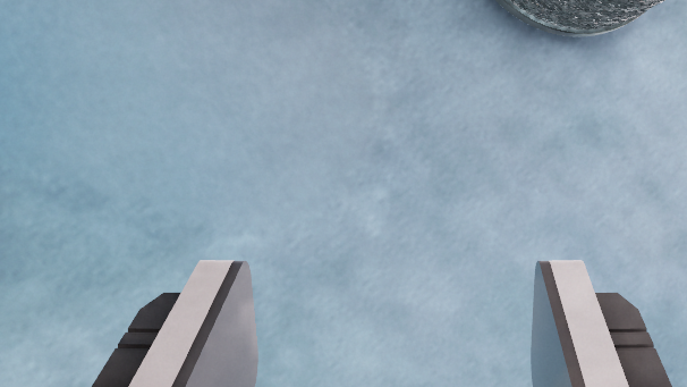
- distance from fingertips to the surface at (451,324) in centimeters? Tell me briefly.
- Something like 16.4 centimeters.
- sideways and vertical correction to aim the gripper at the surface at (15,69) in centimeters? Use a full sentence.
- Move the gripper 11.7 centimeters to the left and 0.2 centimeters up.
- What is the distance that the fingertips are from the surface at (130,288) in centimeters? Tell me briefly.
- approx 16.1 centimeters
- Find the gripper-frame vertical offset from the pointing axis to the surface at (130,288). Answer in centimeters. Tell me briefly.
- It's 6.0 centimeters down.
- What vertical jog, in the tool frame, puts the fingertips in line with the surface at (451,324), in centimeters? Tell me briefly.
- You'd move 8.2 centimeters down.
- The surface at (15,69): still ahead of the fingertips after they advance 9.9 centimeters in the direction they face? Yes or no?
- Yes.
